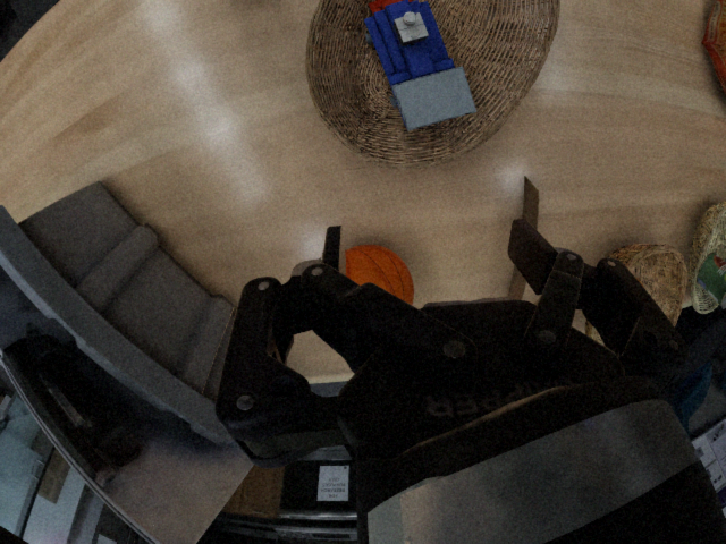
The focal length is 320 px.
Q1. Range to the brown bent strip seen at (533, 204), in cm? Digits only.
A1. 26.5

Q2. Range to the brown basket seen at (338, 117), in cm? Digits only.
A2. 21.3

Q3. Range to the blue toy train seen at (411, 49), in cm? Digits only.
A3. 17.3

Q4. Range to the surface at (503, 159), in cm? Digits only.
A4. 27.3

